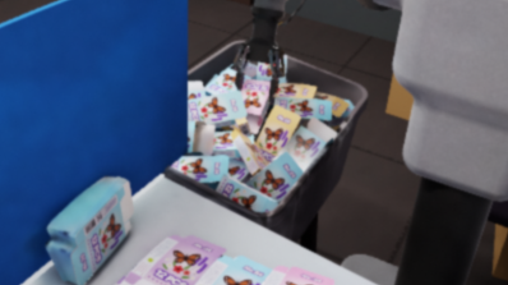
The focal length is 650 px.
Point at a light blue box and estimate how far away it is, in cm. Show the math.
Position in the image: (95, 239)
Endpoints: (56, 267), (128, 181)
Span in the image = √((128 - 56)² + (267 - 181)²) = 112 px
True span ≈ 15.7 cm
Depth = focal length · true span / span in the image = 650 · 15.7 / 112 = 91.1 cm
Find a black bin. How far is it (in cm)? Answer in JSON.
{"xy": [296, 221], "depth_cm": 127.1}
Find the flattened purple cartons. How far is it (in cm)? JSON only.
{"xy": [161, 280], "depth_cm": 88.0}
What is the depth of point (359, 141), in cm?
260.2
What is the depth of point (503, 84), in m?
0.932
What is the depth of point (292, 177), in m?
1.210
